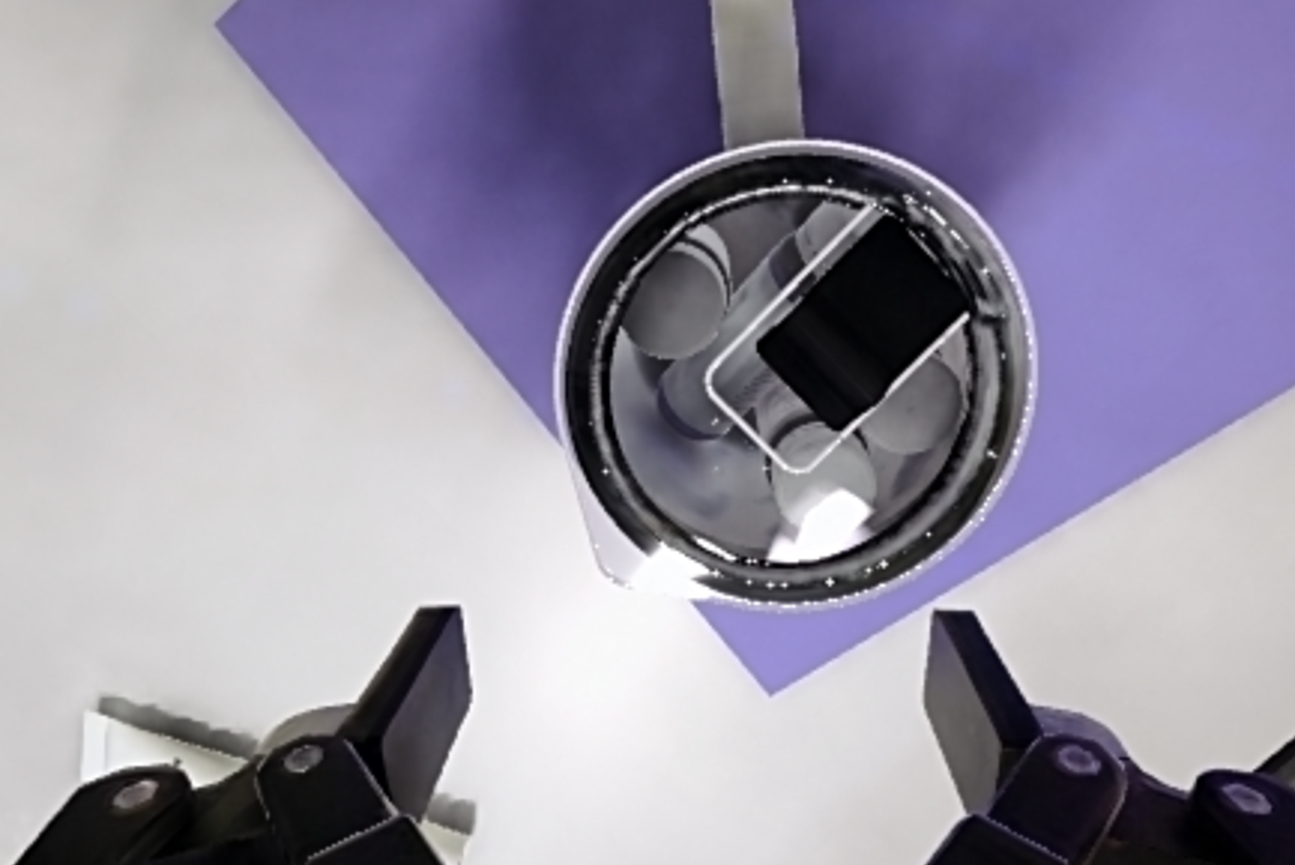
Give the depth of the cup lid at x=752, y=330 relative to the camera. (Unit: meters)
0.150
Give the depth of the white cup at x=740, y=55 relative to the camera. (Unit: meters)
0.141
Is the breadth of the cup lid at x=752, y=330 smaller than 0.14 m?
yes
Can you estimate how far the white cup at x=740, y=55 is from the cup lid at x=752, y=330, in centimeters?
4.7
